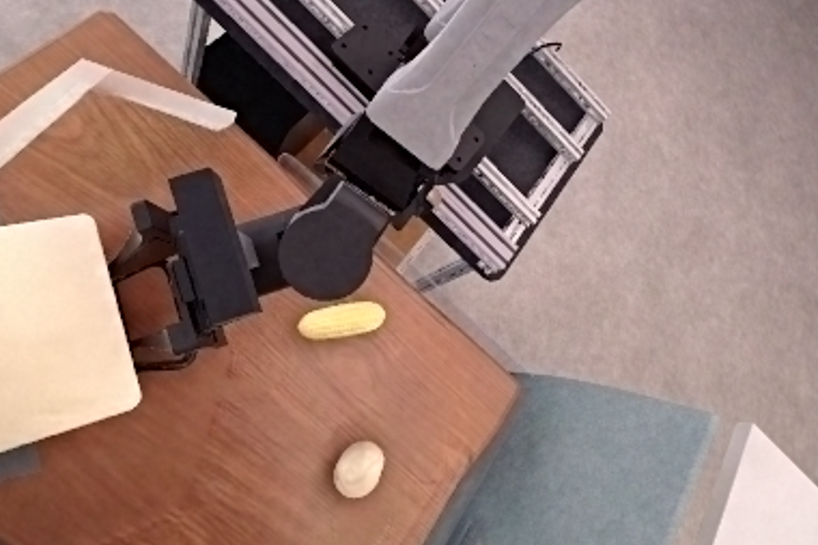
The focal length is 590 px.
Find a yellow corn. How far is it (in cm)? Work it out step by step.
Location: (343, 326)
Endpoints: (299, 327), (384, 313)
Size in pixels = √((384 - 299)² + (327 - 313)²) = 86 px
Actual size ≈ 8.7 cm
Depth = focal length · actual size / size in pixels = 590 · 8.7 / 86 = 59.7 cm
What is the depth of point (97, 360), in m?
0.42
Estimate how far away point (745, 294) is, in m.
1.95
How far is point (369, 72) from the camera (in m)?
0.67
